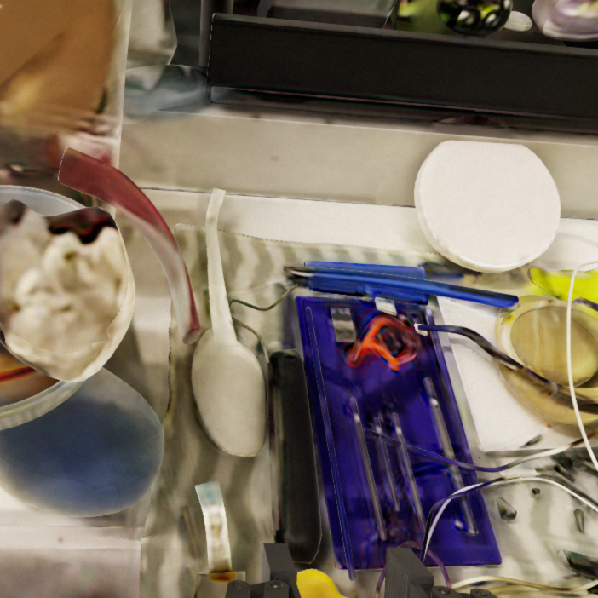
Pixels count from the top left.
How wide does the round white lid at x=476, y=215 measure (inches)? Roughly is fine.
3 inches wide.
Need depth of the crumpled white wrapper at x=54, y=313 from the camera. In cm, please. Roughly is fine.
About 16 centimeters.
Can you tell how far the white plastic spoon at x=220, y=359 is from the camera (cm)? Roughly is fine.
The white plastic spoon at x=220, y=359 sits about 28 centimeters away.
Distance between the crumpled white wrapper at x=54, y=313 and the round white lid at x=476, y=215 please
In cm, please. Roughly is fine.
Estimated: 25 centimeters.
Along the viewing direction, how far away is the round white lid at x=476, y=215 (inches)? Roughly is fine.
Roughly 13 inches from the viewpoint.
